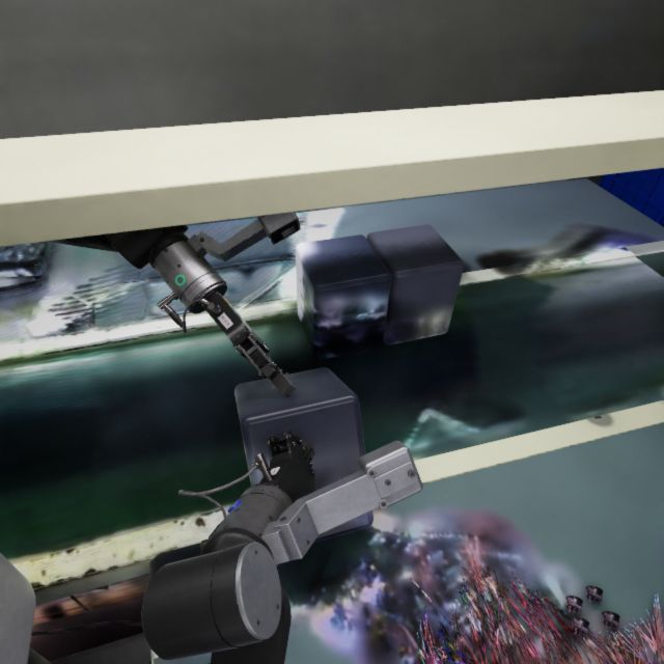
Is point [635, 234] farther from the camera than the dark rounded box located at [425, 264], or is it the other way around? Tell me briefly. Probably point [635, 234].
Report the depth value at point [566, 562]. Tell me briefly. Point [566, 562] sits about 68.0 centimetres away.
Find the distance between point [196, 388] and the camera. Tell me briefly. It's about 91.1 centimetres away.
